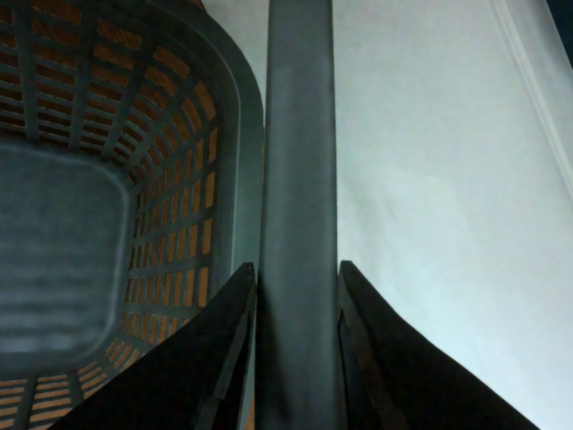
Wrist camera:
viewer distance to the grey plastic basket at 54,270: 13.4in
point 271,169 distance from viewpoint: 4.3in
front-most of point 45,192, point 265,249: point 265,249
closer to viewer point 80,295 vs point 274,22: point 274,22
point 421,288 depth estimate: 19.0in
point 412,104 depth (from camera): 14.9in
